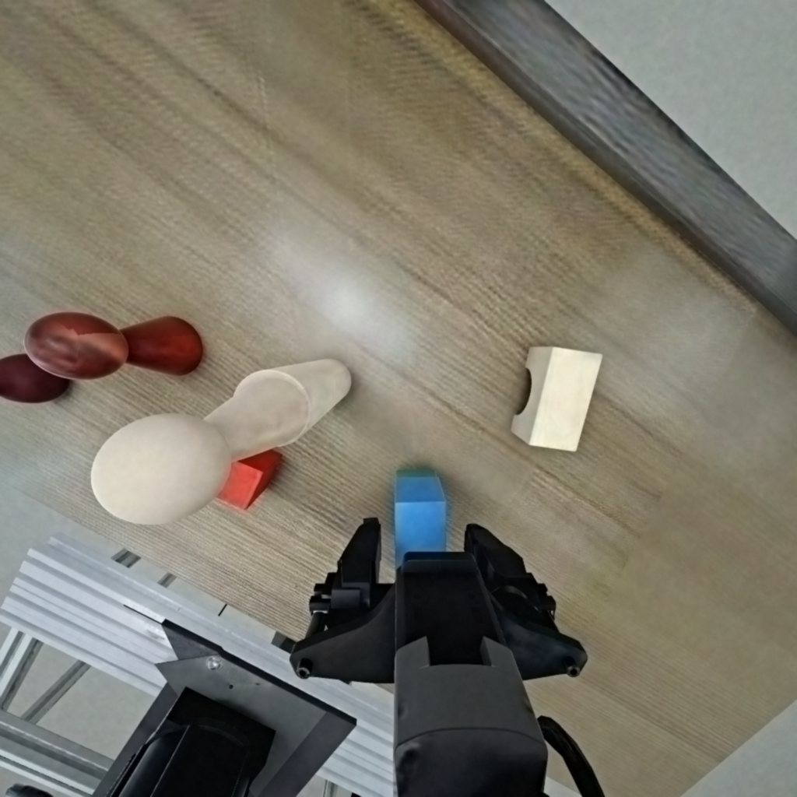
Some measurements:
For alignment with point 631,285, would you move the gripper left or right? Right
Which way is point 59,167 from the hand, and how far along each of the hand's axes? Left 21.8 cm / up 21.3 cm / forward 4.7 cm
in gripper-cam coordinates, is point 628,682 an up move or a down move? Down
Along the gripper frame's vertical axis, how far is point 631,285 from where the gripper points? Up 14.6 cm
In the photo, does point 628,682 appear to the left of the hand? Write 1 for yes and 0 for no. 0
